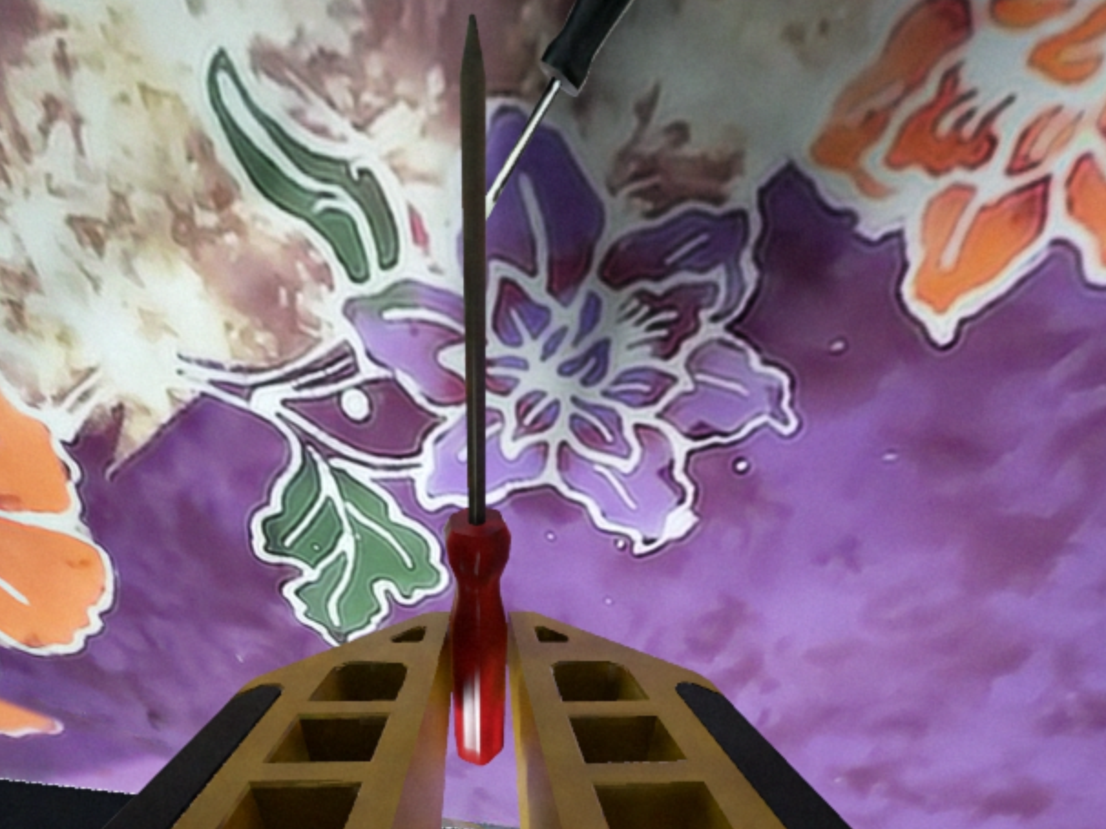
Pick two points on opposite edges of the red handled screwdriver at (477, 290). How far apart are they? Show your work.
Actual span ≈ 11.2 cm
Edge pixels: (477, 25), (477, 765)
Span in pixels = 765 - 25 = 740 px
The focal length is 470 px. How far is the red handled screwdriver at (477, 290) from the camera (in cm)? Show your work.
Distance from the camera = focal length * actual span / span in pixels = 470 * 11.2 / 740 = 7.1 cm
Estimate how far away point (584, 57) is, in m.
0.08
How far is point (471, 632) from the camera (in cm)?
7.9
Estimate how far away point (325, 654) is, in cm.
7.1
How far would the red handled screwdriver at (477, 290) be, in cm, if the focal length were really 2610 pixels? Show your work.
Distance from the camera = focal length * actual span / span in pixels = 2610 * 11.2 / 740 = 39.5 cm
